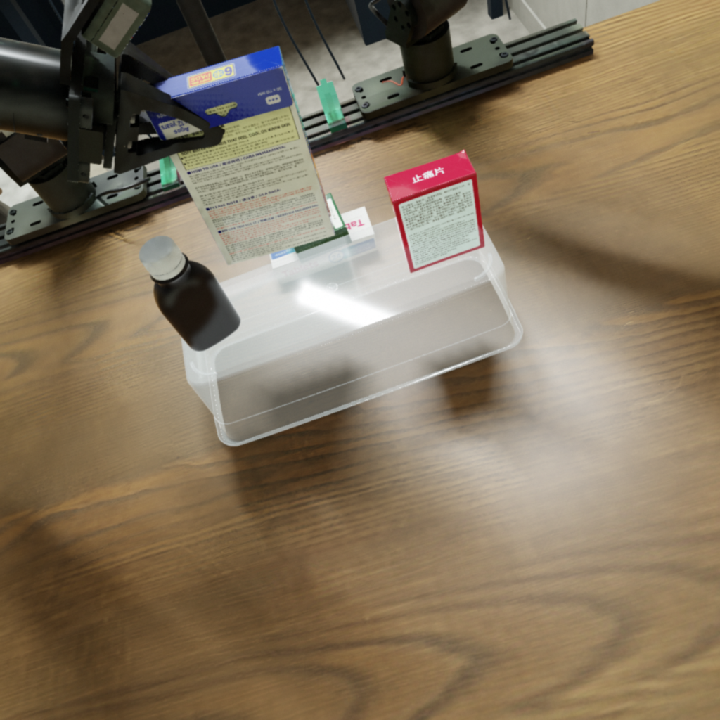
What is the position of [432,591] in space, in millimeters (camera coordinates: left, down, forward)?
(-58, 186, 515)

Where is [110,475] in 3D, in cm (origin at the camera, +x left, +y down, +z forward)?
(25.2, 11.7, 64.8)

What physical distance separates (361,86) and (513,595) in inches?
25.88

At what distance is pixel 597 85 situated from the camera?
791mm

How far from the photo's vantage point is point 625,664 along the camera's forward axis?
457 millimetres

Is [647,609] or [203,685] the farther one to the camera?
[203,685]

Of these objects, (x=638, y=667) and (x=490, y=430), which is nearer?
(x=638, y=667)

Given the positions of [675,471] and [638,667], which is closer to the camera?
[638,667]

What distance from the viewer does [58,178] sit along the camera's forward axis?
0.798 meters

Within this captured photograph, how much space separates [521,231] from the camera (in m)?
0.694

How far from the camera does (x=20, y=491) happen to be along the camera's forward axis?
66.4cm

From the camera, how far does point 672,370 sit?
1.863 ft

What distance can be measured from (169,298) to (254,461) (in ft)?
0.621

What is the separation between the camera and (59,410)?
2.335 feet

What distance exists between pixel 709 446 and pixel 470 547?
0.212 meters

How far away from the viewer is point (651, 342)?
587 mm

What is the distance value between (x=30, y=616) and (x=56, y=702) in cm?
8.5
